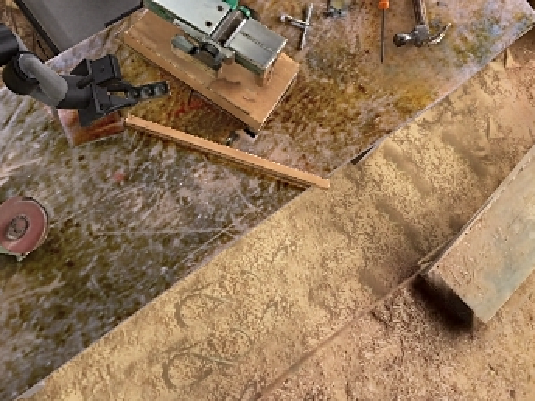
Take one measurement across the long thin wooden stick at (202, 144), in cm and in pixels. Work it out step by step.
Real size ≈ 41.9 cm
Opposite edges: (126, 119), (329, 186)
Apparent size = √((329 - 126)² + (186 - 119)²) = 214 px
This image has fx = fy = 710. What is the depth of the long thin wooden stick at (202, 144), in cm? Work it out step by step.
Depth = focal length · real size / apparent size = 710 · 41.9 / 214 = 139.0 cm
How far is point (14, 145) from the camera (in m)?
1.328
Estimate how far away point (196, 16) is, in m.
1.286
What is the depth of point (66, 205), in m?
1.325
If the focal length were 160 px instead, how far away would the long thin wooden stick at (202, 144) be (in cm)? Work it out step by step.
Depth = focal length · real size / apparent size = 160 · 41.9 / 214 = 31.3 cm
